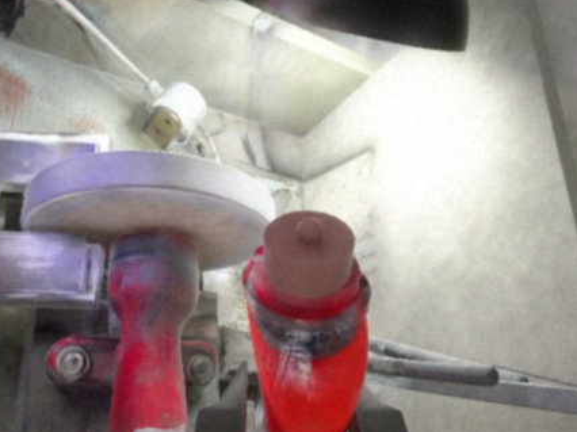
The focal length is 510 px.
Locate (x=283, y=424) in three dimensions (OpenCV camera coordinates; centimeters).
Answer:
(-0.1, 5.2, 12.5)

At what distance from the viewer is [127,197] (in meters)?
0.244

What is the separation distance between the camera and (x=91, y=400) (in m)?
0.275

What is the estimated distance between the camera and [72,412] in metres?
0.268

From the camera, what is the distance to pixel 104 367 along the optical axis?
0.899ft

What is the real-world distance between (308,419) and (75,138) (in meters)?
0.238

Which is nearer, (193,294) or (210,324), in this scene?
(193,294)

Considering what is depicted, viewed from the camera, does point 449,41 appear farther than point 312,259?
Yes

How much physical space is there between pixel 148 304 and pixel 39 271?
0.194 ft

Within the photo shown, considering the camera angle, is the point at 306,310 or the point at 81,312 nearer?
the point at 306,310

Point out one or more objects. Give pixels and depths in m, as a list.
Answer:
- bottle (310, 290): 0.118 m

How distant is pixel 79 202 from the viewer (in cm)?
24.7

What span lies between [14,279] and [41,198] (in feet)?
0.162

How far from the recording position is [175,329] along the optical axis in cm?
27.3

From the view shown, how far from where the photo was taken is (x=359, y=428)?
0.132 meters

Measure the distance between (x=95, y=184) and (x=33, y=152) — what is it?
82mm

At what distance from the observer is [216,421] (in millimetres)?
133

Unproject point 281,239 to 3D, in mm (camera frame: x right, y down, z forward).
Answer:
(-2, 6, 121)
